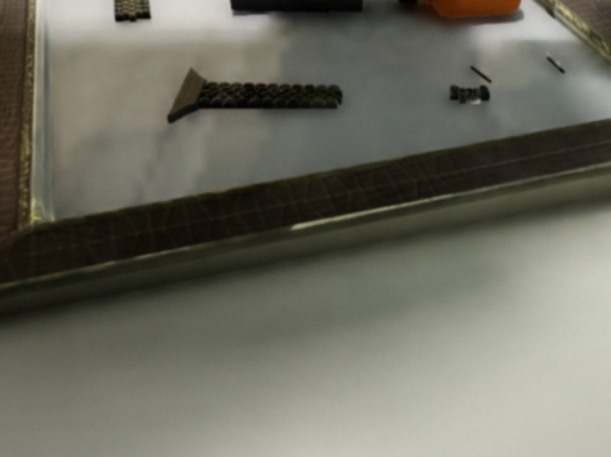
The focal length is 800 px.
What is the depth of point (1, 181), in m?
0.221
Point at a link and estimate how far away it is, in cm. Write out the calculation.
Position in the image: (459, 94)
Edge pixels: (449, 94), (489, 94)
Apparent size = 489 - 449 = 40 px
Actual size ≈ 1.3 cm
Distance = focal length · actual size / apparent size = 800 · 1.3 / 40 = 26.0 cm
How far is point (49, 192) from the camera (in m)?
0.222
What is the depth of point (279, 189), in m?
0.220
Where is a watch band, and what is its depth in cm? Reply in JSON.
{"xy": [258, 96], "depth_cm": 26.4}
